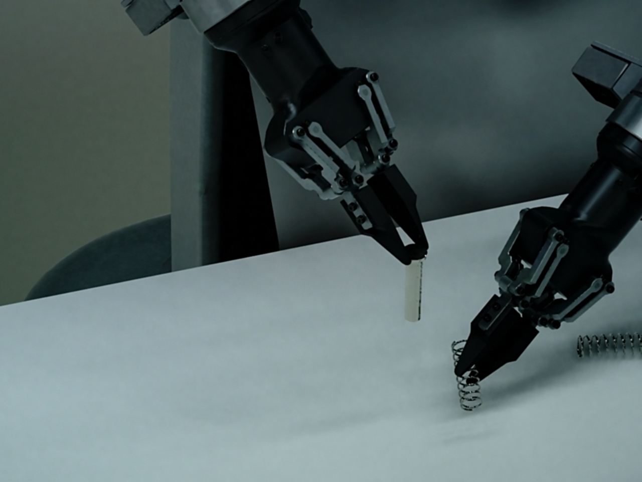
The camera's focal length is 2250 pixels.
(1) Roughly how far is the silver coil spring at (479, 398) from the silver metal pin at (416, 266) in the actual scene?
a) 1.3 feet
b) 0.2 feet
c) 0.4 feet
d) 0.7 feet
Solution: c)
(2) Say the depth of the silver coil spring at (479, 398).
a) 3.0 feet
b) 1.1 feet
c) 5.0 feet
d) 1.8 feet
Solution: c)
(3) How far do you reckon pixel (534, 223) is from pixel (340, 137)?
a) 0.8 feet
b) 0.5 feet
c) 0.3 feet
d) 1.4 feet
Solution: b)
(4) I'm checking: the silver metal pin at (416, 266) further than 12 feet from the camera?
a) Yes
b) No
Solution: b)
